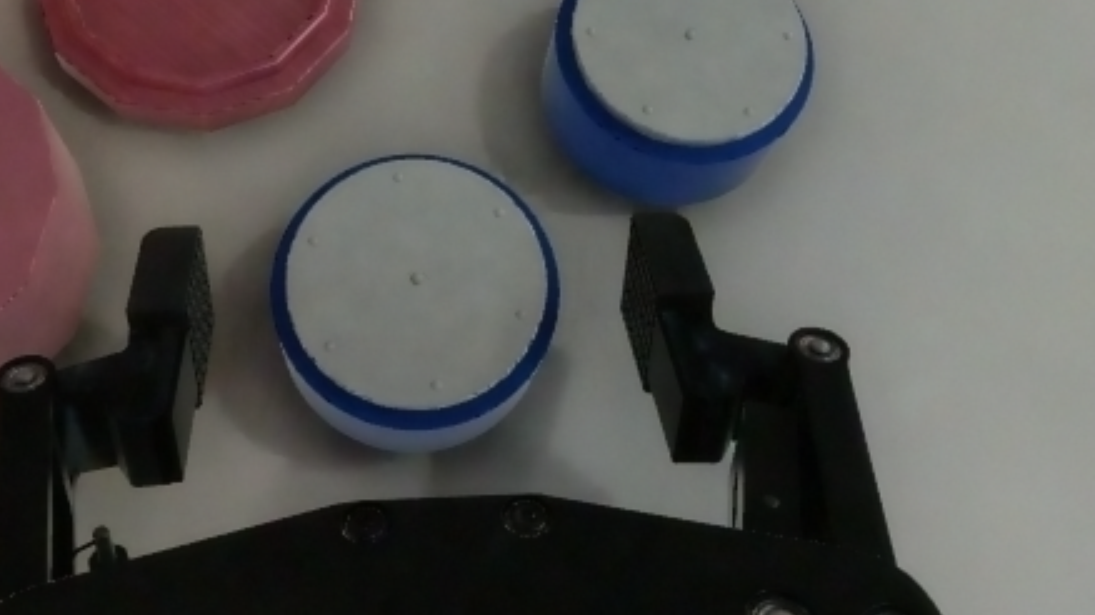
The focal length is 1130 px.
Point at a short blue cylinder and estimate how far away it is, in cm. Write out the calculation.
Pixel: (448, 296)
Endpoints: (415, 155), (415, 451)
Apparent size = 451 - 155 = 296 px
True size ≈ 4.5 cm
Distance = focal length × true size / apparent size = 1130 × 4.5 / 296 = 17.2 cm
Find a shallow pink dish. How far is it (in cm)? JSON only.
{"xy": [171, 33], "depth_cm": 20.3}
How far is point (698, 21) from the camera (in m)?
0.19
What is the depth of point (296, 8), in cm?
20.6
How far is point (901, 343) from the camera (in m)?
0.19
